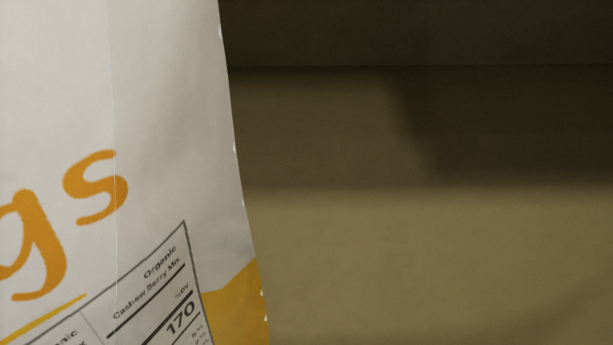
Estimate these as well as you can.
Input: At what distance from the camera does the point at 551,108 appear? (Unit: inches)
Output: 16.0
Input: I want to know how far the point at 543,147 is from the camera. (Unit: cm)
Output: 37.5
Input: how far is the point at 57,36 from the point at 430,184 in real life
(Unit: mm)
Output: 308
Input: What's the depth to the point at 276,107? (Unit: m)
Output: 0.403
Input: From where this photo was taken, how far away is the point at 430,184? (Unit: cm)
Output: 34.8
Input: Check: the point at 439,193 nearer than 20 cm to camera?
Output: No.
